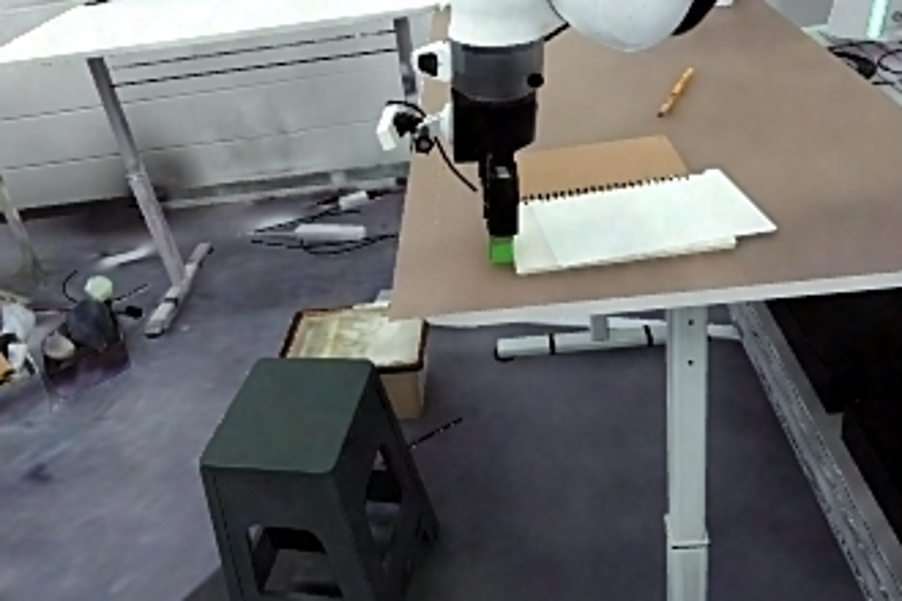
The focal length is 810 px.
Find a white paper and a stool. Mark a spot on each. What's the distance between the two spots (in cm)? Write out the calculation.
White paper: pixel (572, 236), depth ~ 81.5 cm
Stool: pixel (318, 419), depth ~ 130.4 cm
Difference across the image ~ 43.8 cm
Depth difference = 130.4 - 81.5 = 48.9 cm
Distance = sqrt(difference across the image**2 + depth difference**2) = sqrt(43.8**2 + 48.9**2) = 65.6 cm
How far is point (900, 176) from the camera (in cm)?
83.2
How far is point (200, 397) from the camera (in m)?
2.147
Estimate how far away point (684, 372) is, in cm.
89.9
